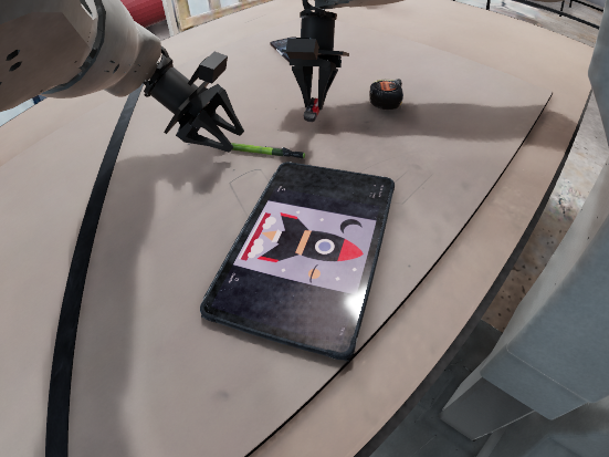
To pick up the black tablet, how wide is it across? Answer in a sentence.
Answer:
To fit around the black tablet, the fingers should spread 16.7 centimetres.
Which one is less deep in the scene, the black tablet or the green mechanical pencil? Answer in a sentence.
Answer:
Of the two, the black tablet and the green mechanical pencil, the one nearest the camera is the black tablet.
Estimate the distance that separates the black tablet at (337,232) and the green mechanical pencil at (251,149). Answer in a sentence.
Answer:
Measured in 3D, the distance from the black tablet at (337,232) to the green mechanical pencil at (251,149) is 22.0 centimetres.
